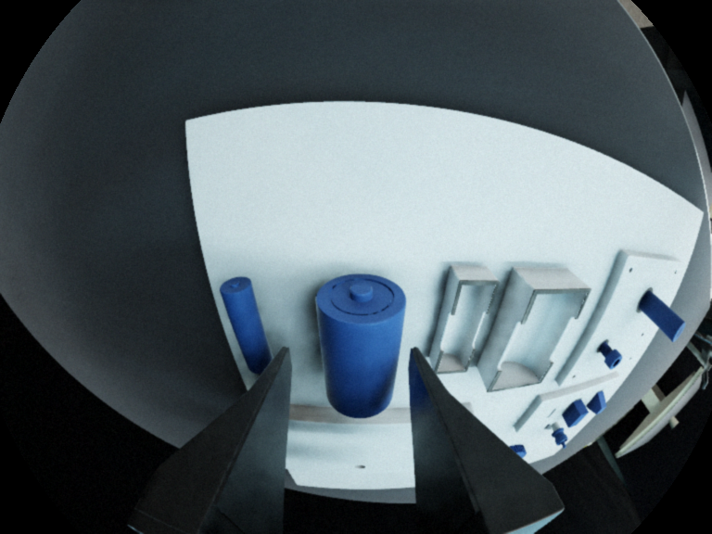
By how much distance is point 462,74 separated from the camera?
77 mm

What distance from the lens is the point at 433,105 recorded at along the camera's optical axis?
0.084 m

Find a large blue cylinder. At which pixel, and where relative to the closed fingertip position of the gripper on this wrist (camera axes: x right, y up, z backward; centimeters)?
(362, 338), offset (0.5, 1.5, 2.0)

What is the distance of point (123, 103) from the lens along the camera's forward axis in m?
0.076

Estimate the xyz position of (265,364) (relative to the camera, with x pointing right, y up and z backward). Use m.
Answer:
(-0.045, -0.049, -0.120)

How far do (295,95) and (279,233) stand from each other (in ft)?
0.180

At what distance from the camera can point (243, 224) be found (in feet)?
0.329

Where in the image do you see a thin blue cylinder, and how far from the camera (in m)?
(242,309), 0.103 m

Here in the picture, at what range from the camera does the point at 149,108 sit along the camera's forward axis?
7.9 cm

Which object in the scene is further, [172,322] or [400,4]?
[172,322]

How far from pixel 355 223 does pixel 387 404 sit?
0.082 meters

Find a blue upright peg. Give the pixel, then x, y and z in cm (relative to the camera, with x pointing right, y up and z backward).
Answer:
[649,305], at (20.2, -2.6, -9.9)

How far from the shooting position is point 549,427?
0.191 metres

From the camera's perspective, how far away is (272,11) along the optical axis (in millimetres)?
65

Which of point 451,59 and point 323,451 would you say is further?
point 323,451

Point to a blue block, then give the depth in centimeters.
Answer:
(572, 415), 15.2 centimeters

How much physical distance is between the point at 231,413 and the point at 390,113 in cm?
10.9

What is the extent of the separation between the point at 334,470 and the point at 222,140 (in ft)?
0.830

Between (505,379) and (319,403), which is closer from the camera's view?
(505,379)

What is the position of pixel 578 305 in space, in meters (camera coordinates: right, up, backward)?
(0.108, -0.019, -0.095)

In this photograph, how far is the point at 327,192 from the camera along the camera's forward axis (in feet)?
0.310
